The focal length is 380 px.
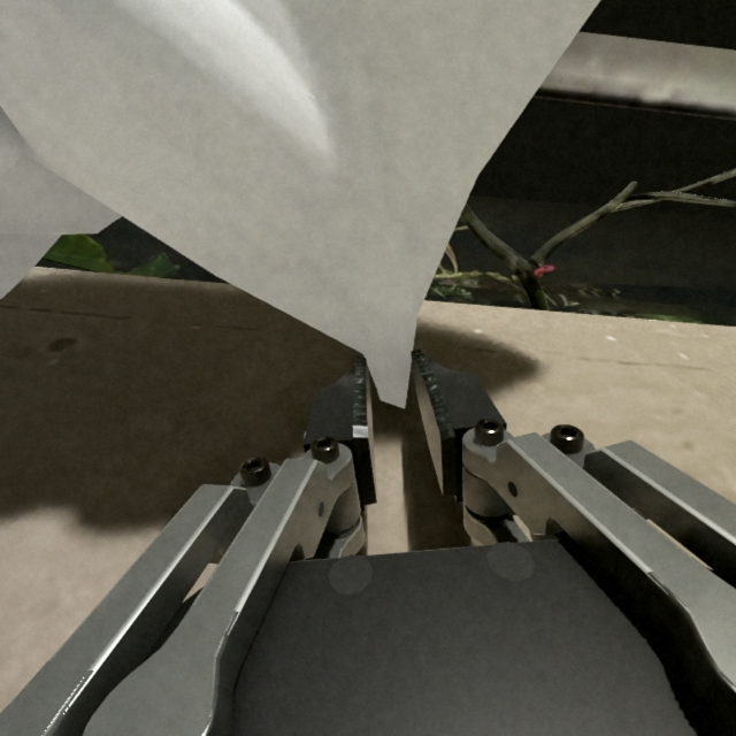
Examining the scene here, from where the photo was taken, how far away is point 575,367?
17.6 cm

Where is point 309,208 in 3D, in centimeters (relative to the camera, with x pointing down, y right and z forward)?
(-3.9, -1.4, 9.4)

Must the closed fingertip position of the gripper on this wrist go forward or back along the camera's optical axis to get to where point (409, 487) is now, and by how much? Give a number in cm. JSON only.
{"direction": "back", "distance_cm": 2.0}

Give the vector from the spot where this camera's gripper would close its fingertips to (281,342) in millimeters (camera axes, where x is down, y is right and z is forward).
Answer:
(-11, -48, 36)

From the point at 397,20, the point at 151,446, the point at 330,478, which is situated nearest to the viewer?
the point at 330,478

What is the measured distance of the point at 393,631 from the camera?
4.2cm

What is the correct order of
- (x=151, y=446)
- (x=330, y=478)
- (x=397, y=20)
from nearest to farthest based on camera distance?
(x=330, y=478)
(x=397, y=20)
(x=151, y=446)

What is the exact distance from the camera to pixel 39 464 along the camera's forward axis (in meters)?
0.117

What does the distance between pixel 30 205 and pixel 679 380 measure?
0.242 metres

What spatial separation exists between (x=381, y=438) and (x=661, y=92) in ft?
0.694

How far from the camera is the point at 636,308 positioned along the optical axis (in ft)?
4.835

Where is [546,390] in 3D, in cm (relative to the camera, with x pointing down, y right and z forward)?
(0.9, 7.5, 16.1)

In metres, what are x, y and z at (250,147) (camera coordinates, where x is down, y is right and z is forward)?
(-0.045, -0.024, 0.078)

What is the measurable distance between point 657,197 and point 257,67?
45.0 centimetres

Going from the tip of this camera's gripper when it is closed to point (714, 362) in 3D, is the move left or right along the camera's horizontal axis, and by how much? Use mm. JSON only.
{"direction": "right", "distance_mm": 161}

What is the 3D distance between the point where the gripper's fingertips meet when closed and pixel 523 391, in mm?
62

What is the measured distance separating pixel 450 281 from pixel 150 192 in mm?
1559

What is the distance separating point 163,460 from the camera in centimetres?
12.1

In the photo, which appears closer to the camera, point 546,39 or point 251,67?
point 251,67

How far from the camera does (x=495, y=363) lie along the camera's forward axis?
0.174 m

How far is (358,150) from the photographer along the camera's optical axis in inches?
3.87

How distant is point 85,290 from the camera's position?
0.201 m

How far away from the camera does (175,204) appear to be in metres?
0.081

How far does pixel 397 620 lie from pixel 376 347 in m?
0.090

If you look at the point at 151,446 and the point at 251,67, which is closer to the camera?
the point at 251,67

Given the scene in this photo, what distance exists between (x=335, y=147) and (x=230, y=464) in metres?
0.096
